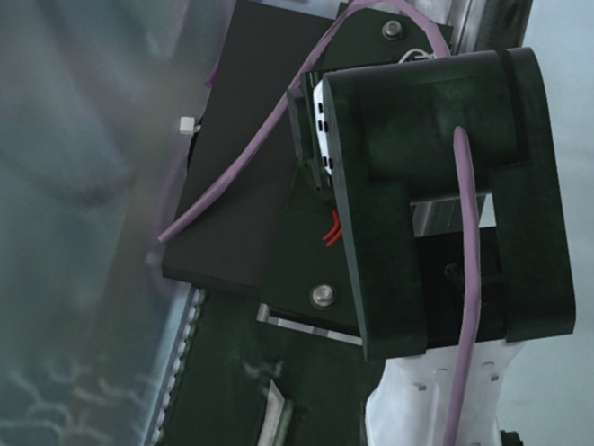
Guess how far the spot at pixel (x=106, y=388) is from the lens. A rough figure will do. About 1.4m
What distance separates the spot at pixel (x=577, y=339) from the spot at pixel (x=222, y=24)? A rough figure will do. About 0.3m
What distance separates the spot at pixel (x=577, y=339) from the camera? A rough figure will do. About 1.4m
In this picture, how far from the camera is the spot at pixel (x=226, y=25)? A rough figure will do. About 1.5m
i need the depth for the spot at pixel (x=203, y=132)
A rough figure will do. About 1.4m
